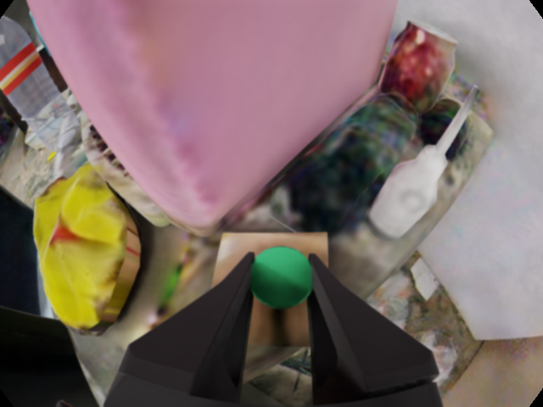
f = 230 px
- Need the farther of the green cylinder located at (x=277, y=281) and the dark red glass jar located at (x=412, y=64) from the camera.
a. the green cylinder b. the dark red glass jar
- b. the dark red glass jar
- How far is the dark red glass jar located at (x=412, y=64) away from the empty plastic bottle located at (x=40, y=114)?
a. 26 inches b. 10 inches c. 16 inches d. 43 inches
- c. 16 inches
- In this image, is the green cylinder located at (x=277, y=281) narrower than 1.8 inches?
a. No b. Yes
- b. Yes
